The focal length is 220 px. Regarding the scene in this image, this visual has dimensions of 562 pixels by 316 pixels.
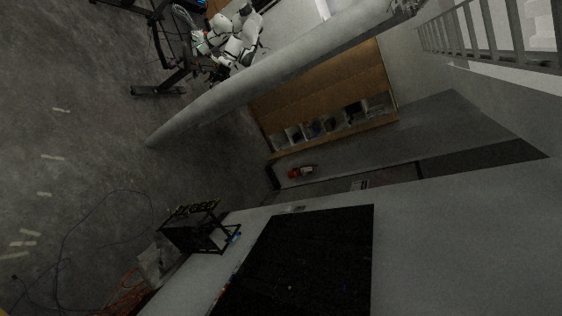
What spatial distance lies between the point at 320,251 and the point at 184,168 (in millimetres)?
1821

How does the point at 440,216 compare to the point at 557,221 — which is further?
the point at 440,216

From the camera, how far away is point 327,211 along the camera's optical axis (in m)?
1.633

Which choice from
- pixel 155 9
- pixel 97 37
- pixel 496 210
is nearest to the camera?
pixel 496 210

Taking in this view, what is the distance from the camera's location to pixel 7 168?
4.646ft

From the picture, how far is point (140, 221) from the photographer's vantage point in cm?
196.3

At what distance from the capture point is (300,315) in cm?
101.1

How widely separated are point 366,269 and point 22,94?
8.402 feet

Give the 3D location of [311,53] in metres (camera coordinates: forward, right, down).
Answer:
(0.918, 0.129, -0.444)

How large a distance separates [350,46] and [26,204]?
7.730 ft

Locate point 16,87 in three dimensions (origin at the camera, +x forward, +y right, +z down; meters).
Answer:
(1.544, -1.898, -0.507)

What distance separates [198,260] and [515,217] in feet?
7.122

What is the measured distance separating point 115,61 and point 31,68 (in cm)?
63.9

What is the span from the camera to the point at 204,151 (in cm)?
274.2

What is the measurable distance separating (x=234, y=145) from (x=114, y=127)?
4.882ft

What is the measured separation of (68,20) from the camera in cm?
190.8

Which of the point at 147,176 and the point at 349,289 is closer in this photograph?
the point at 349,289

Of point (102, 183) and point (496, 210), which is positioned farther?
point (102, 183)

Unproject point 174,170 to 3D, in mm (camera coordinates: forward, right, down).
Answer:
(2350, -1164, 139)

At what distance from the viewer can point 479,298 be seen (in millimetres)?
795

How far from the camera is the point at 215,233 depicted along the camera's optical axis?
2.299 m

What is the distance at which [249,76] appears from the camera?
44.95 inches

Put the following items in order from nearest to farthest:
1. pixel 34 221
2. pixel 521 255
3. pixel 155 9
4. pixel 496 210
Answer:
pixel 521 255 → pixel 496 210 → pixel 34 221 → pixel 155 9
